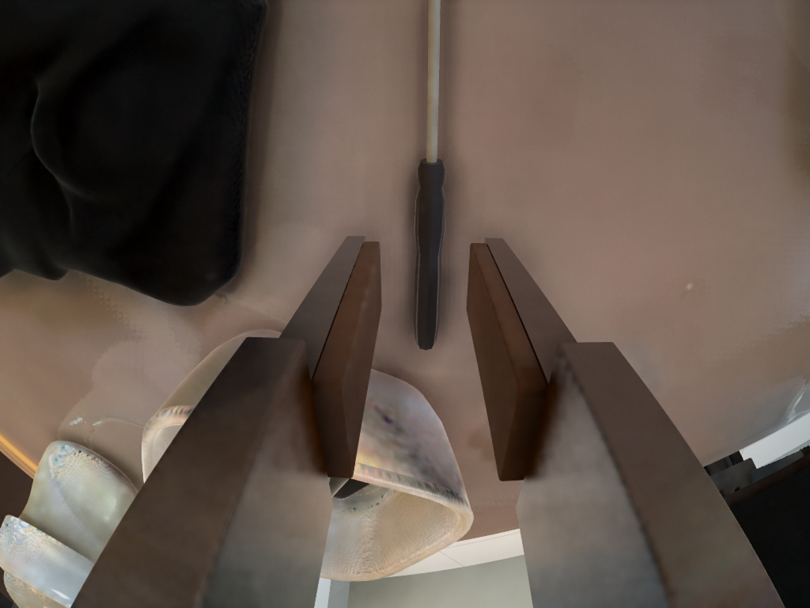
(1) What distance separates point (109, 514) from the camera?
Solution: 6.4 inches, roughly.
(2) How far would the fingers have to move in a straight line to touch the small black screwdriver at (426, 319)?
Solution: About 0.8 inches straight-line.
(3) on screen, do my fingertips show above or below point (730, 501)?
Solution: The fingertips appear above point (730, 501) in the shot.
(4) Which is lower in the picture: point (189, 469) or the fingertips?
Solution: In the picture, point (189, 469) appears lower than the fingertips.
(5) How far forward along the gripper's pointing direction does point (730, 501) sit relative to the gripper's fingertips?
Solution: Point (730, 501) is 4.2 inches ahead.
